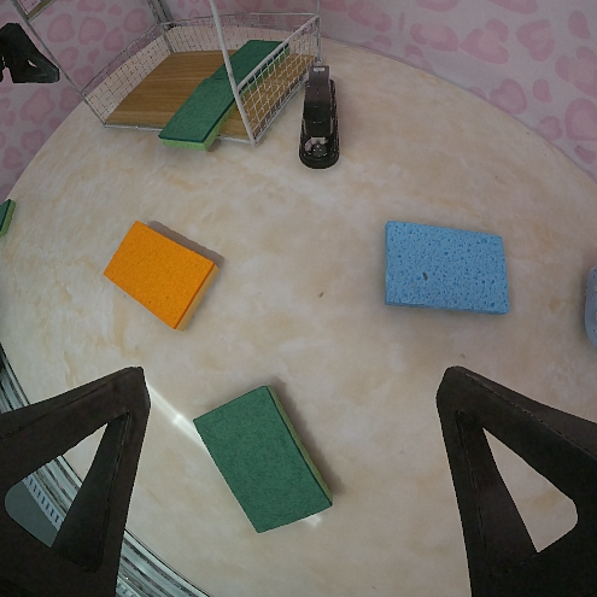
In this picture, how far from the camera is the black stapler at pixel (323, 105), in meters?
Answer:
It's about 0.224 meters away.
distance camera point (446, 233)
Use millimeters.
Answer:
Roughly 234 millimeters from the viewpoint.
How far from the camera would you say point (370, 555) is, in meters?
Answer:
0.187 meters.
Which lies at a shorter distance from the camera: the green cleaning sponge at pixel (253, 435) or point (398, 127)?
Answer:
The green cleaning sponge at pixel (253, 435) is closer.
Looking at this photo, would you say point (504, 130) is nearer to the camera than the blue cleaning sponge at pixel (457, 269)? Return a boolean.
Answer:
False
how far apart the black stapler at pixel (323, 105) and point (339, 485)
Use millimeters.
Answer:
I'd say 331 millimeters.
